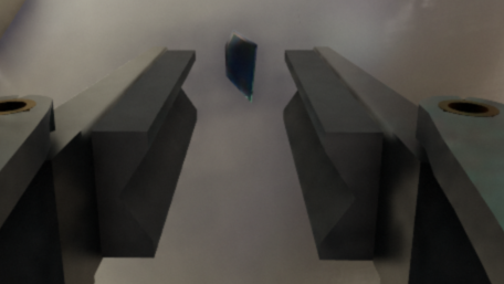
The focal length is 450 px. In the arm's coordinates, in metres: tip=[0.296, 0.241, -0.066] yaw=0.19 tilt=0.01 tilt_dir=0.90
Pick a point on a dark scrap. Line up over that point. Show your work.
Dark scrap: at (234, 72)
Spot straight below the gripper: (240, 73)
Error right in the picture ≈ -0.002 m
Error up in the picture ≈ 0.000 m
Picture right, in the arm's axes = (cos(yaw), sin(yaw)) = (cos(0.19), sin(0.19)) = (0.982, 0.189)
Picture up, in the arm's axes = (-sin(yaw), cos(yaw)) = (-0.189, 0.982)
Move = error right · picture right + error up · picture up = -0.002 · (0.982, 0.189) + 0.000 · (-0.189, 0.982) = (-0.002, 0.000) m
Target = tip + move = (0.296, 0.241) + (-0.002, 0.000) = (0.294, 0.241) m
Distance to move = √((-0.002)² + 0.000²) = 0.002 m
Lined up before the move (within 0.02 m)? 0.002 < 0.02, so yes
